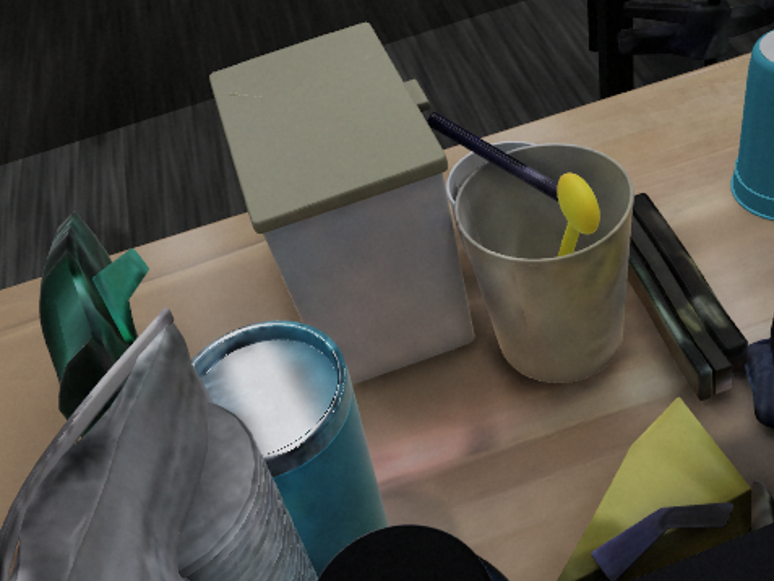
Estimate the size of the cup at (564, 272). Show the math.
True size ≈ 14.3 cm
Edge pixels: (527, 146), (594, 374)
Apparent size = √((594 - 527)² + (374 - 146)²) = 238 px
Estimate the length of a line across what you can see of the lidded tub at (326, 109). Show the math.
True size ≈ 22.1 cm
Edge pixels: (300, 42), (407, 364)
Apparent size = √((407 - 300)² + (364 - 42)²) = 339 px
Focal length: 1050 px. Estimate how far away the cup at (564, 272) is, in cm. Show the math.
Distance = focal length × true size / apparent size = 1050 × 14.3 / 238 = 63.1 cm
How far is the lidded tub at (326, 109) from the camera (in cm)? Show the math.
Distance = focal length × true size / apparent size = 1050 × 22.1 / 339 = 68.5 cm
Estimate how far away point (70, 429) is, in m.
0.33
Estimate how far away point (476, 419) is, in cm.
63.7
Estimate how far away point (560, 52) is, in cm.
269.5
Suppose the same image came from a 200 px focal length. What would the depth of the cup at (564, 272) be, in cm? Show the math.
Distance = focal length × true size / apparent size = 200 × 14.3 / 238 = 12.0 cm
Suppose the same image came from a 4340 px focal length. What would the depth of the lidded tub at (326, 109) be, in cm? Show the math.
Distance = focal length × true size / apparent size = 4340 × 22.1 / 339 = 282.9 cm
